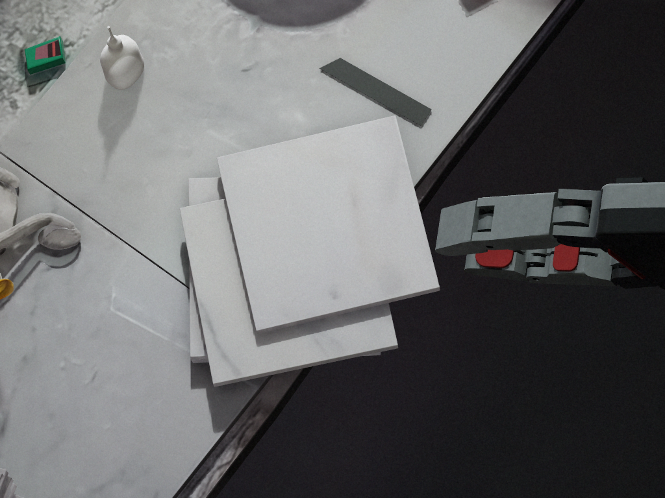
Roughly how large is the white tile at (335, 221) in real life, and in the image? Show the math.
Actual size ≈ 15.0 cm
Opposite edges: (237, 245), (418, 202)
Size in pixels = √((418 - 237)² + (245 - 202)²) = 186 px
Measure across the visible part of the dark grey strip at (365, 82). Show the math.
Actual size ≈ 9.5 cm
Opposite edges: (329, 62), (425, 117)
Size in pixels = √((425 - 329)² + (117 - 62)²) = 111 px
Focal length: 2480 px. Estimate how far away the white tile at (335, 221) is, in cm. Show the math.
Depth = focal length · actual size / size in pixels = 2480 · 15.0 / 186 = 200.0 cm
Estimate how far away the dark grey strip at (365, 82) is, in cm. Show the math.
Depth = focal length · actual size / size in pixels = 2480 · 9.5 / 111 = 212.3 cm
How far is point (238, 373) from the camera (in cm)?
197.1
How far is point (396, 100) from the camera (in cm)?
206.4
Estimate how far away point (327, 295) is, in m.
1.977
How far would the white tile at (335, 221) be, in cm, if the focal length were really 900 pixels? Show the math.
Depth = focal length · actual size / size in pixels = 900 · 15.0 / 186 = 72.6 cm
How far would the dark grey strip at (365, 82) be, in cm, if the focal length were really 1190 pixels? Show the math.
Depth = focal length · actual size / size in pixels = 1190 · 9.5 / 111 = 101.8 cm
